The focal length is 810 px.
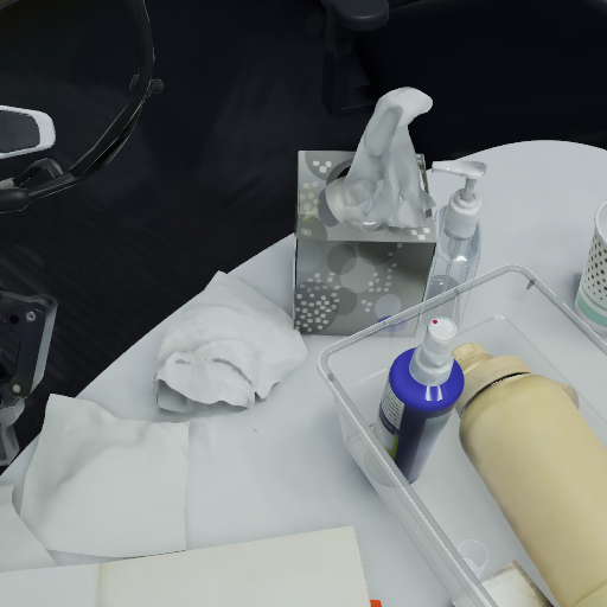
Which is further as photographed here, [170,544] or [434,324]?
[170,544]

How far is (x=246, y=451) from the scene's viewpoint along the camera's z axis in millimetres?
670

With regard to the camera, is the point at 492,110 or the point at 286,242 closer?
the point at 286,242

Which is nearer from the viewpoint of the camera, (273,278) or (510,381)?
(510,381)

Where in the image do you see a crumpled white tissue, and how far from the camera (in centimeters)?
(259, 352), 69.7 centimeters

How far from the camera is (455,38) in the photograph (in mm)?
1413

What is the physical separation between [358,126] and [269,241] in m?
0.476

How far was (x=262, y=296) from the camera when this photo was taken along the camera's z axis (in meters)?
0.759

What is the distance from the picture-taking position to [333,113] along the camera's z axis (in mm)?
1425

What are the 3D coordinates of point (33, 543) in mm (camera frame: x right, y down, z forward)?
(-202, 180, 604)

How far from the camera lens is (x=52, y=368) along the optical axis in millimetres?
1590

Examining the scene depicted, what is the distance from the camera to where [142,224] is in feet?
6.073

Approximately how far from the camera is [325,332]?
0.744m

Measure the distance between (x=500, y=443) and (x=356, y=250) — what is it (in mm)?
191

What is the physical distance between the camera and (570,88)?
133.2cm

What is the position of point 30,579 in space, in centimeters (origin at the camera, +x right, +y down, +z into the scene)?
(-18.6, 18.7, 54.9)

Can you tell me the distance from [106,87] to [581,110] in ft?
4.427

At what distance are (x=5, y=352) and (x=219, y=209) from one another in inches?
22.93
